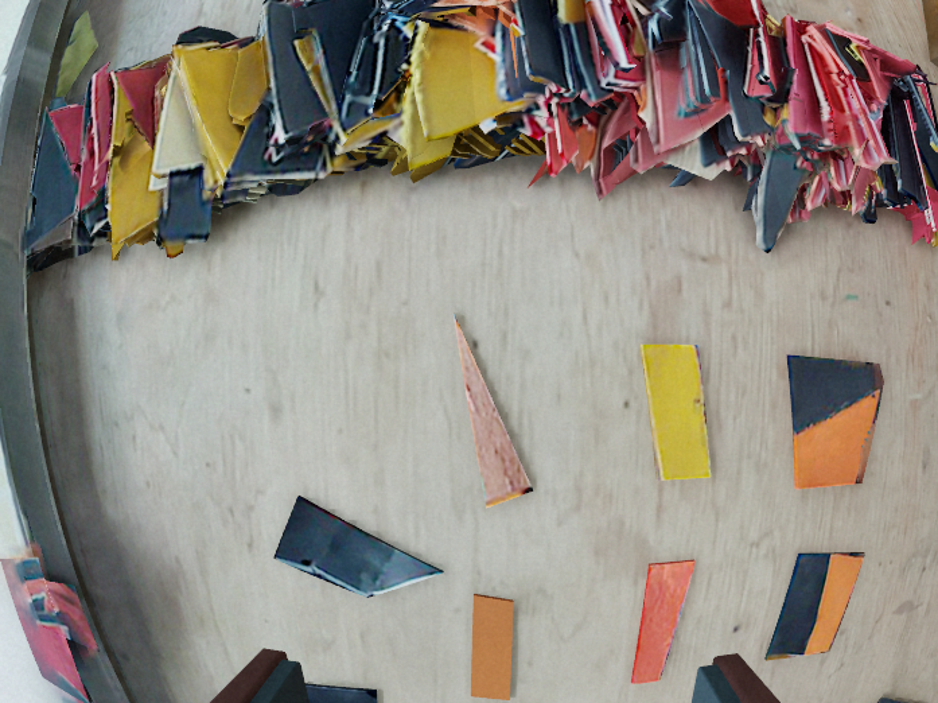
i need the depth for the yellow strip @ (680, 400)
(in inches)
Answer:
7 in
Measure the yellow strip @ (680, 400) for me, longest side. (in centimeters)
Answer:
5 cm
